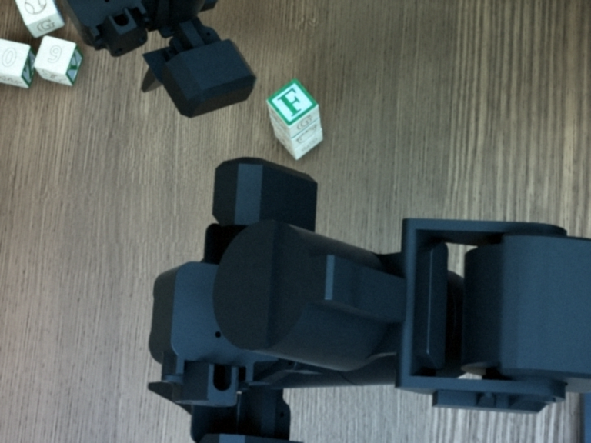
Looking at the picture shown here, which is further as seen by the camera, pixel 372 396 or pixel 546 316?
pixel 372 396

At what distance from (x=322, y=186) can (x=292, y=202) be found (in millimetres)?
383

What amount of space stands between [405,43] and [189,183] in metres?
0.224

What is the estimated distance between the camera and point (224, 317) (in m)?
0.542

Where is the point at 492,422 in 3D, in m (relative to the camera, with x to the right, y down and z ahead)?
(0.158, 0.161, 1.000)

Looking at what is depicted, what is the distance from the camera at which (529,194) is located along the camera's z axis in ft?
3.433

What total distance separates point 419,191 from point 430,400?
175 millimetres

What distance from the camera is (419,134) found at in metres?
1.066

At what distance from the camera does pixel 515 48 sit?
1.080 m

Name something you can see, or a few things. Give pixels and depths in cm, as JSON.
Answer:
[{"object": "cube", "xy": [292, 117], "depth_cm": 97.7}]

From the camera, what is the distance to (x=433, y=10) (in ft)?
3.589

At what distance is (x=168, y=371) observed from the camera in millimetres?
593

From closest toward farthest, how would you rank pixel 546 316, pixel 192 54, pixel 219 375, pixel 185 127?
pixel 546 316, pixel 219 375, pixel 192 54, pixel 185 127

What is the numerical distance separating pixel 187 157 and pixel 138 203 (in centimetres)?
5.7

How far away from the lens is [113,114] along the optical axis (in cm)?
108.8

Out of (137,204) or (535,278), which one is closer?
(535,278)

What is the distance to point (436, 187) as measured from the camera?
105.3 cm

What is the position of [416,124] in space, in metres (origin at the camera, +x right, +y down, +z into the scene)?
(0.104, -0.083, 1.068)
